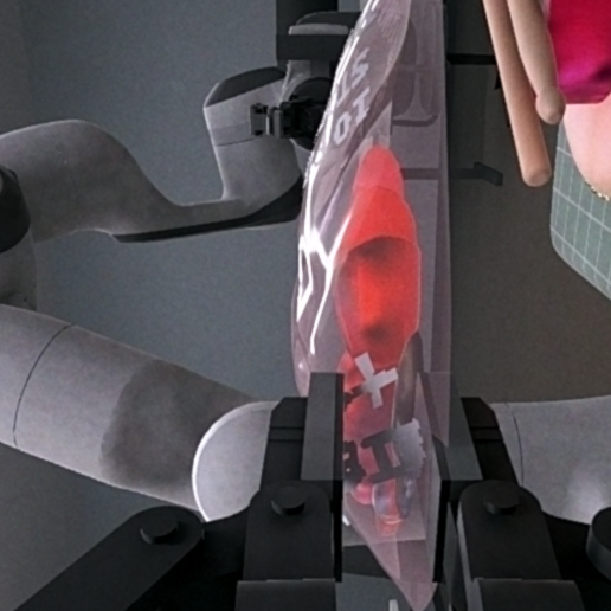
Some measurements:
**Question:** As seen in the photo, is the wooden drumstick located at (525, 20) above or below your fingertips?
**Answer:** Above

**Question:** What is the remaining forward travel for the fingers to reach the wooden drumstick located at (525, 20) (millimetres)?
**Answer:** 320 mm

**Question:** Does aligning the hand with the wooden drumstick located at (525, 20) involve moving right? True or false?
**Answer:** True

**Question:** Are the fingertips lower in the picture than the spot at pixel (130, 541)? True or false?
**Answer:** False

